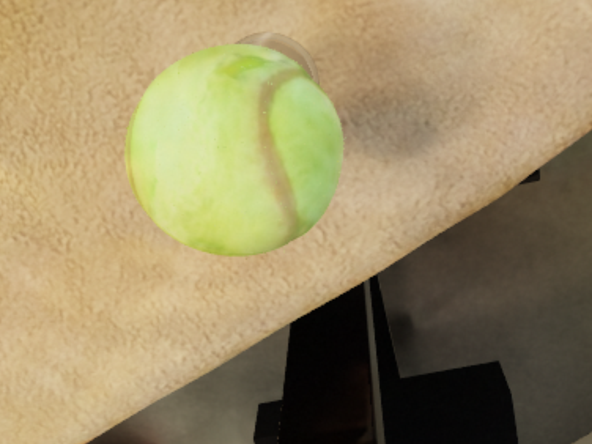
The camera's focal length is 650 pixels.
Operator: Point [233, 392] or the tennis ball @ [238, 151]: which one is nearer the camera?
Robot: The tennis ball @ [238, 151].
Operator: distance the tennis ball @ [238, 151] and point [410, 336]
Robot: Roughly 1.180 metres.
Operator: How far into the scene is point [578, 37], counting from the camera?
Robot: Roughly 0.254 metres.
Operator: Checking: how far is point [496, 216] from my camera right now?
Robot: Roughly 1.163 metres.
Operator: What depth does the camera see point [362, 340] at?
Robot: Roughly 0.621 metres.
Operator: How far from the camera would you say point [447, 244] is?
Robot: Roughly 1.196 metres.
Operator: Find the depth of point [457, 392].
Robot: Roughly 1.083 metres.
